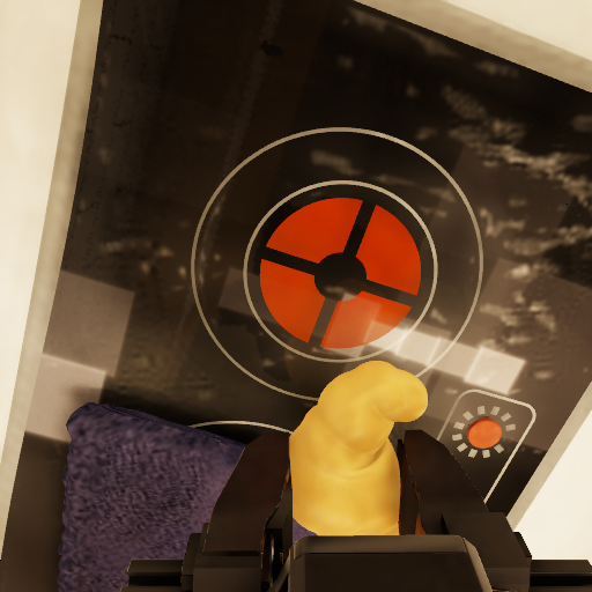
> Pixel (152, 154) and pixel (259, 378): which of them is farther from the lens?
pixel (259, 378)
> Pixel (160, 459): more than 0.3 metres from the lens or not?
no
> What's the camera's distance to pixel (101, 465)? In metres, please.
approx. 0.175 metres
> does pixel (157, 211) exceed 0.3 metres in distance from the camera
no
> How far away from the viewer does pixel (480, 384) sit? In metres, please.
approx. 0.181 metres
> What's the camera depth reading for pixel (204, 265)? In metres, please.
approx. 0.166 metres
